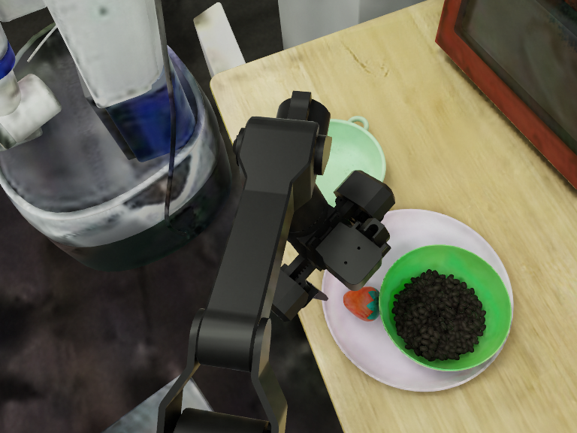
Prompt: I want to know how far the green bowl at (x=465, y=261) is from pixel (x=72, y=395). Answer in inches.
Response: 49.3 in

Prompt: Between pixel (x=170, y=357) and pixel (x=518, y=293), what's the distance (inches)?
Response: 42.8 in

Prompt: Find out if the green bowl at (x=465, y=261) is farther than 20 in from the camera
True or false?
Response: true

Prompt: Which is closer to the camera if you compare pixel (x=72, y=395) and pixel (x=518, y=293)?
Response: pixel (x=518, y=293)

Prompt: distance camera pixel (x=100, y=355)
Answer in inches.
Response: 63.8 in

